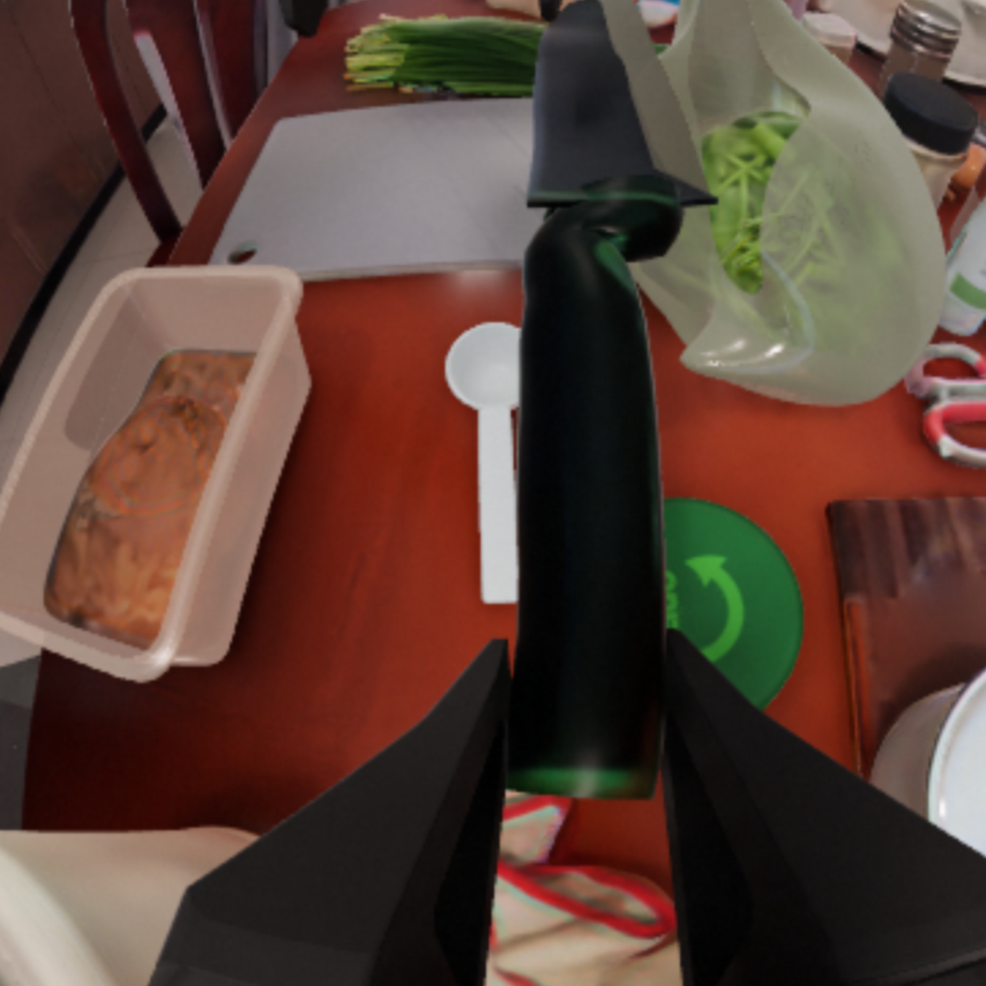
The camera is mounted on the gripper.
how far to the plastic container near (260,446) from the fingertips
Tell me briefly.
About 21.3 centimetres straight-line.
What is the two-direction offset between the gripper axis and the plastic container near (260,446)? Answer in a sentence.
Move 14.2 centimetres to the left and 2.9 centimetres down.
